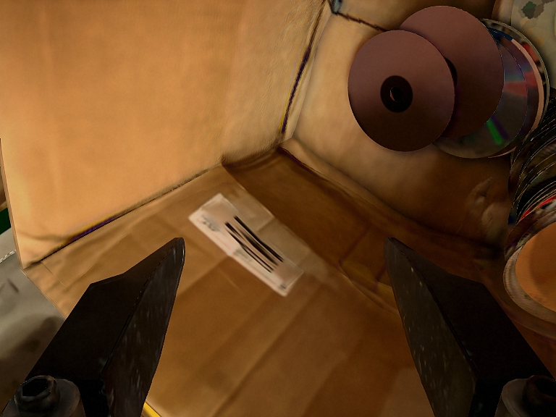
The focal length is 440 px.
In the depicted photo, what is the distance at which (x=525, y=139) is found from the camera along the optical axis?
37.3cm

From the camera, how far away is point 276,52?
417 mm

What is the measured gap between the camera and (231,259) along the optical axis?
0.337 metres

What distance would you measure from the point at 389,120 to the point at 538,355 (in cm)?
25.1

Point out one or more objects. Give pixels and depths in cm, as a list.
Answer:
- disc (502,118): 37.6 cm

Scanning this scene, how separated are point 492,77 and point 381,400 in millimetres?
271

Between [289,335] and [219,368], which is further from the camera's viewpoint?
[289,335]

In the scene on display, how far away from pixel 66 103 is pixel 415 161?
0.346 metres

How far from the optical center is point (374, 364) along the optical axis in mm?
311

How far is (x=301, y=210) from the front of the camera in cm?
41.8

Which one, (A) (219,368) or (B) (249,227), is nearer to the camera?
(A) (219,368)

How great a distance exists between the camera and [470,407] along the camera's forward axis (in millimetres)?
69

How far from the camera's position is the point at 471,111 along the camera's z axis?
0.394m

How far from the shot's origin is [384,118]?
0.459m

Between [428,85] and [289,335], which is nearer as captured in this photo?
[289,335]

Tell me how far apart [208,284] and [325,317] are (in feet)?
0.302

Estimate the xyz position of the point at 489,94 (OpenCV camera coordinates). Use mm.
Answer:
(180, -97, 374)

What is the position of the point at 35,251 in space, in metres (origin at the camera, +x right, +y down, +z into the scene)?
(-0.146, 0.026, 0.265)
